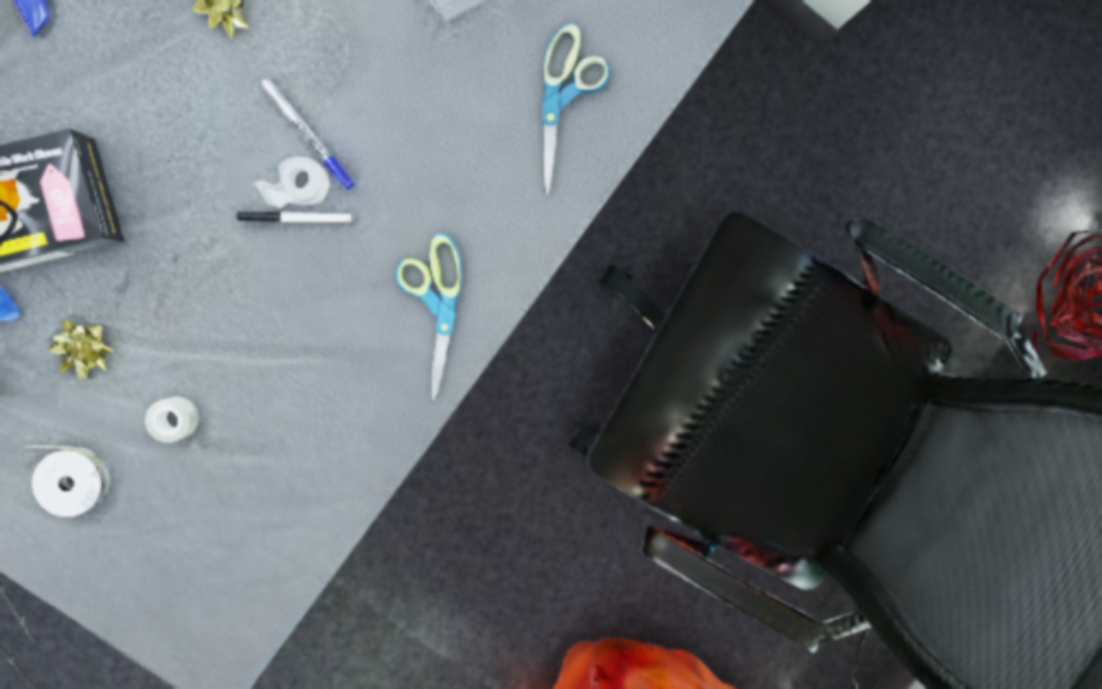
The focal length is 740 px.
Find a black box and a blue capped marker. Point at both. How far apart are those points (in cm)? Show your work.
Black box: at (55, 212), depth: about 86.1 cm
Blue capped marker: at (309, 136), depth: about 90.8 cm
Offset across the image: about 29.6 cm
Depth offset = 90.8 - 86.1 = 4.7 cm
Straight-line distance = sqrt(offset across the image^2 + depth offset^2) = sqrt(29.6^2 + 4.7^2) = 30.0 cm
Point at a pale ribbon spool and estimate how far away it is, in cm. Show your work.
Pixel: (55, 502)
Opposite edges: (67, 446), (67, 516)
Apparent size = 516 - 446 = 70 px
Physical size: about 8.6 cm
Distance = focal length * physical size / apparent size = 740 * 8.6 / 70 = 90.9 cm
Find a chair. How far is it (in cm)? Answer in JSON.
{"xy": [939, 538], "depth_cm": 107.9}
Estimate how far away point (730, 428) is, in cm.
122.3
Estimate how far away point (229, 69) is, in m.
0.913
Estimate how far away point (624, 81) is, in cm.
93.3
